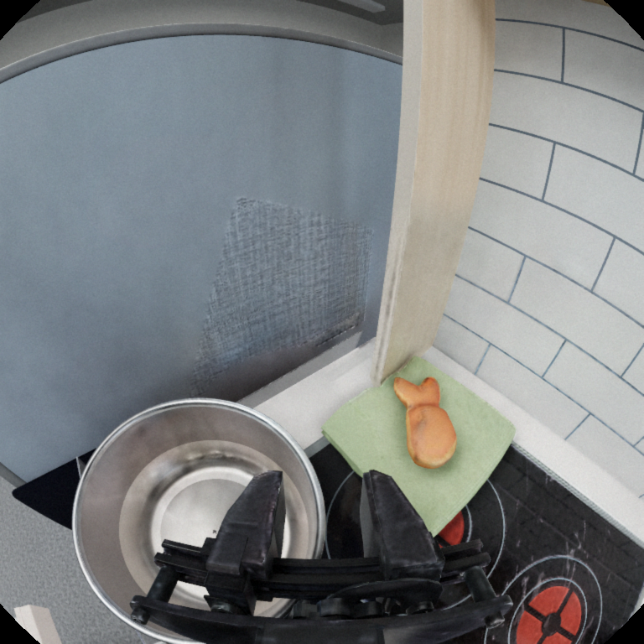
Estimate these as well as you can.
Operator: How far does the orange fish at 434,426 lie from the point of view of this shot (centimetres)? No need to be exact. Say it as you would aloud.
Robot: fifteen centimetres
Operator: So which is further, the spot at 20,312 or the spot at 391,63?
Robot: the spot at 391,63
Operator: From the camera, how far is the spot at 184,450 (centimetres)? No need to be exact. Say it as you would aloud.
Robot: fifteen centimetres
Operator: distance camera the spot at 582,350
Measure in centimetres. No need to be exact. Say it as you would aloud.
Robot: fourteen centimetres
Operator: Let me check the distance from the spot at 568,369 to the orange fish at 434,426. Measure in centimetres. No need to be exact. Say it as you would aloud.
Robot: eleven centimetres
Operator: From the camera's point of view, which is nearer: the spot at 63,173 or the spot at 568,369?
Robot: the spot at 63,173
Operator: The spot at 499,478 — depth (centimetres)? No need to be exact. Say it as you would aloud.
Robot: fifteen centimetres
